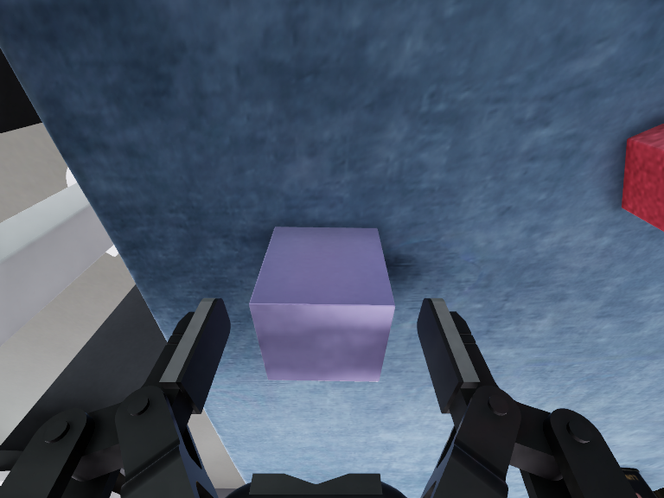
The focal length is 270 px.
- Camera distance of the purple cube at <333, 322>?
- I'd say 9.7 cm.
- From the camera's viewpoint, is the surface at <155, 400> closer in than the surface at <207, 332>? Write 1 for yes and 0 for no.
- 1
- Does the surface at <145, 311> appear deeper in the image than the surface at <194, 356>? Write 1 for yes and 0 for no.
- 1
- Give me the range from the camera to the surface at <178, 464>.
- Somewhere near 6.2 cm.
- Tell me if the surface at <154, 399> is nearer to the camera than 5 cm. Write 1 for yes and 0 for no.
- 0
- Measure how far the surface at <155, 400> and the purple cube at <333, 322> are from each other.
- Close to 5.7 cm.
